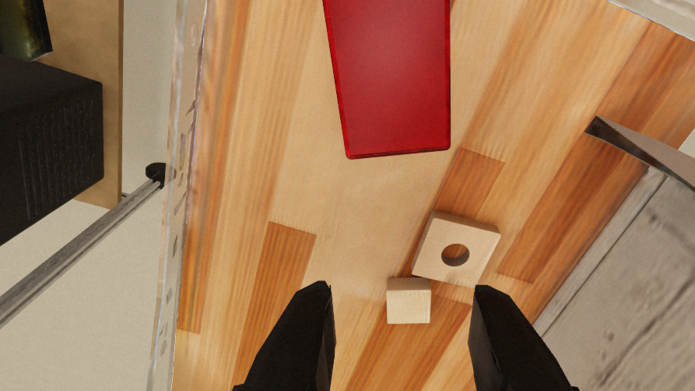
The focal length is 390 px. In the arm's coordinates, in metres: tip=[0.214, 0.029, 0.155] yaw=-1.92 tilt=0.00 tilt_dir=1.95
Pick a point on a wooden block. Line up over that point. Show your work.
Wooden block: at (472, 260)
Spot straight below the gripper: (396, 179)
Gap right in the picture ≈ 0.048 m
Gap up in the picture ≈ -0.052 m
Picture right, in the arm's axes = (cos(yaw), sin(yaw)) = (cos(-1.92), sin(-1.92)) = (-0.342, -0.940)
Picture up, in the arm's axes = (-sin(yaw), cos(yaw)) = (0.940, -0.342)
Move = gap right * picture right + gap up * picture up = 0.048 * (-0.342, -0.940) + (-0.052) * (0.940, -0.342) = (-0.065, -0.027) m
New position = tip + move = (0.214, 0.029) + (-0.065, -0.027) = (0.149, 0.002) m
Length of the move = sqrt((-0.065)^2 + (-0.027)^2) = 0.070 m
Lined up before the move (within 0.02 m)? 0.070 >= 0.02, so no
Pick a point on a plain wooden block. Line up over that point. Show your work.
Plain wooden block: at (408, 305)
Spot straight below the gripper: (396, 179)
Gap right in the picture ≈ 0.009 m
Gap up in the picture ≈ -0.085 m
Picture right, in the arm's axes = (cos(yaw), sin(yaw)) = (cos(-1.92), sin(-1.92)) = (-0.342, -0.940)
Picture up, in the arm's axes = (-sin(yaw), cos(yaw)) = (0.940, -0.342)
Move = gap right * picture right + gap up * picture up = 0.009 * (-0.342, -0.940) + (-0.085) * (0.940, -0.342) = (-0.083, 0.021) m
New position = tip + move = (0.214, 0.029) + (-0.083, 0.021) = (0.131, 0.050) m
Length of the move = sqrt((-0.083)^2 + 0.021^2) = 0.086 m
Lined up before the move (within 0.02 m)? 0.086 >= 0.02, so no
